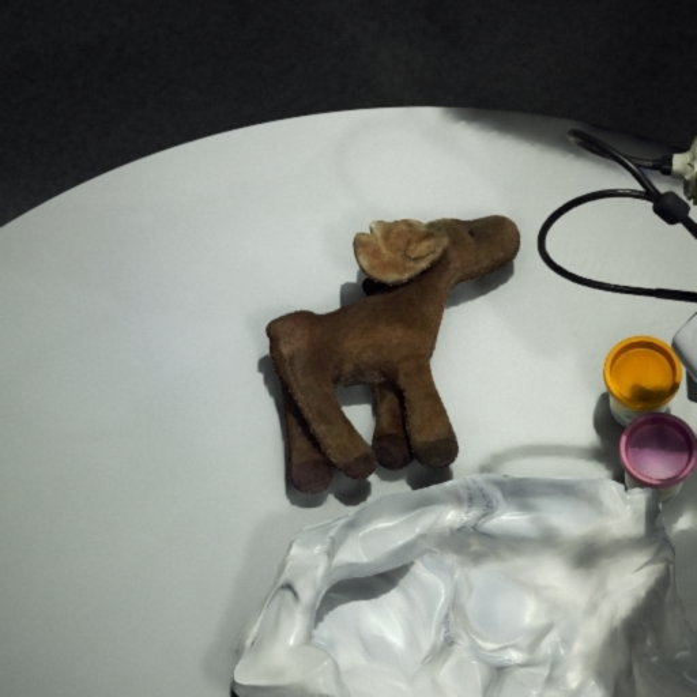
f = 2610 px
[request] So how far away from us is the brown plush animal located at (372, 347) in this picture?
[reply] 1.72 m.
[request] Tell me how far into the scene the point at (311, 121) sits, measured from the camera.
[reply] 1.84 m.
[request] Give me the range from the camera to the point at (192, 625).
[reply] 1.69 m.
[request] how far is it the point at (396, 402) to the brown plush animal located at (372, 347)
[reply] 0.04 m.
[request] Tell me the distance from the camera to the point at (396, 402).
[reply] 1.73 m.
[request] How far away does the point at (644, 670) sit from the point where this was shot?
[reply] 1.63 m.
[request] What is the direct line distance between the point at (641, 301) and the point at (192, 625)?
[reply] 0.38 m.
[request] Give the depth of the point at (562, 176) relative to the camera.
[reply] 1.82 m.
